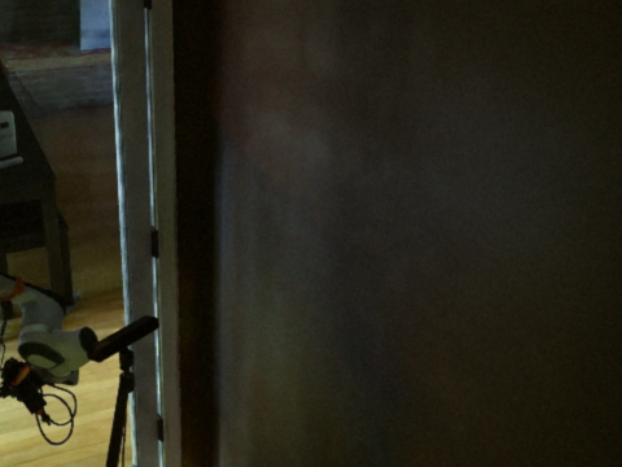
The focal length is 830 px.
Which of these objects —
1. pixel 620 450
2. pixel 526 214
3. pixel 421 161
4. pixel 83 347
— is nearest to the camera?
pixel 620 450

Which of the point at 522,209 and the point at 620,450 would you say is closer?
the point at 620,450

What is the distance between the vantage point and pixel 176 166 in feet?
7.984

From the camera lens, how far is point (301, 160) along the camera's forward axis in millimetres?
1858

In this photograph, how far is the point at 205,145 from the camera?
2.444 meters

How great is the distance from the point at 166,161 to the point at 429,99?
1.198 metres

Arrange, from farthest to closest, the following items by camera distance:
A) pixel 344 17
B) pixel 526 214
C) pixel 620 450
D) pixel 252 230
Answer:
pixel 252 230 > pixel 344 17 > pixel 526 214 > pixel 620 450

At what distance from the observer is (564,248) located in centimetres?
113.1

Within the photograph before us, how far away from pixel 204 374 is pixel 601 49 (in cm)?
207.6

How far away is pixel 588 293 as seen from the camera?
3.617 ft

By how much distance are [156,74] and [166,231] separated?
0.489 m

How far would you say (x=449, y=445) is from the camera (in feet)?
4.845

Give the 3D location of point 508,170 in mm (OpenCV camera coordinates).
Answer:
(284, -90, 1211)

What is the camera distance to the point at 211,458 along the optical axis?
9.683 feet

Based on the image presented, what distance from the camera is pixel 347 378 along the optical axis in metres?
1.813

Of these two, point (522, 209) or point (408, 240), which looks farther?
point (408, 240)

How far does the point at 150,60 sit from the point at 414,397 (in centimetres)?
121.3

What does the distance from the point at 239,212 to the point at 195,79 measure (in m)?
0.399

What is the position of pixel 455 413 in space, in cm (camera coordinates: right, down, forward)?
(24.7, 30.8, 144.1)

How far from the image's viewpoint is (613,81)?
100.9 centimetres

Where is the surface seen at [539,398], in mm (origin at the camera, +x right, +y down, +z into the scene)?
(332, 241, 1228)

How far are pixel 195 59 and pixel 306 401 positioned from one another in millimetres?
985

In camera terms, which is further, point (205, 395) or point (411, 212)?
point (205, 395)
